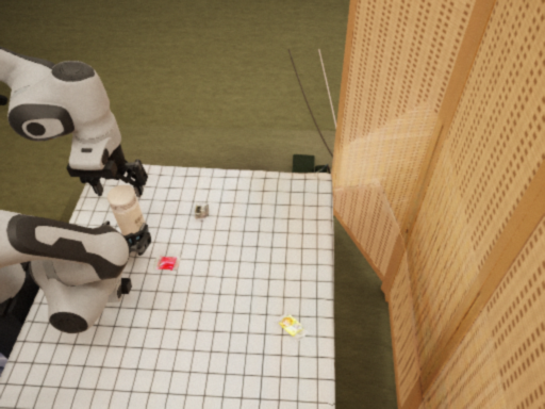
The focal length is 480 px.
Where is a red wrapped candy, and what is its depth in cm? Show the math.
Position in the image: (168, 264)
Endpoints: (154, 261), (178, 264)
Apparent span = sqrt((178 - 154)^2 + (264 - 261)^2) = 24 px
True span: about 6.2 cm
Depth = focal length * true span / apparent span = 480 * 6.2 / 24 = 124.0 cm
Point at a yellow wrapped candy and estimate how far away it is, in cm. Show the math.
Position in the image: (299, 331)
Endpoints: (280, 316), (302, 337)
Apparent span = sqrt((302 - 280)^2 + (337 - 316)^2) = 30 px
True span: about 7.0 cm
Depth = focal length * true span / apparent span = 480 * 7.0 / 30 = 112.0 cm
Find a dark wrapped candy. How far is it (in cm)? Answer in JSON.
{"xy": [203, 215], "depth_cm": 128.8}
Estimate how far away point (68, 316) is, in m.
0.87
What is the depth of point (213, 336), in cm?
106.8
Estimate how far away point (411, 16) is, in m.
1.24
